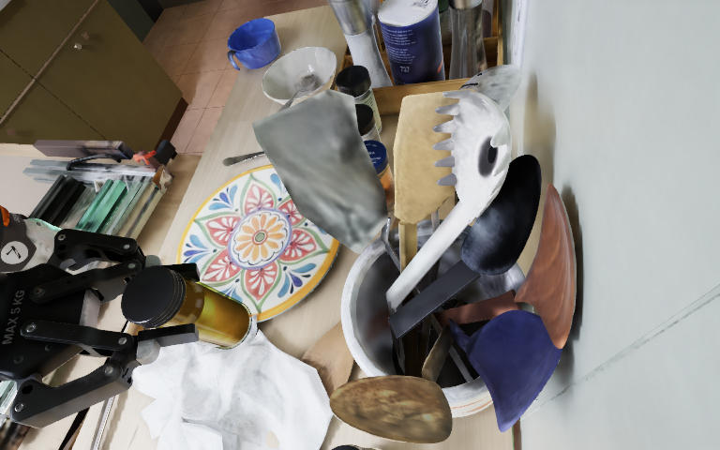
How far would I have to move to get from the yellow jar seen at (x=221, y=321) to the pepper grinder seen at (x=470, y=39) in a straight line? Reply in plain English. 500 millimetres
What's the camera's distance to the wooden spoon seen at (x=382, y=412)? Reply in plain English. I'd estimate 187 millimetres.
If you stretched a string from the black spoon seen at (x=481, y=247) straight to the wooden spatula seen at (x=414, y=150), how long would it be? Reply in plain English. Estimated: 82 millimetres.
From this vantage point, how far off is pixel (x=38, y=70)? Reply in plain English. It's roughly 1628 millimetres from the lens.
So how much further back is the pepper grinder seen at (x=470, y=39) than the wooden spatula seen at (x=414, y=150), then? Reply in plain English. About 304 millimetres.
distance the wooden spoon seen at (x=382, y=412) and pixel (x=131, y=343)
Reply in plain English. It comes to 183 millimetres.
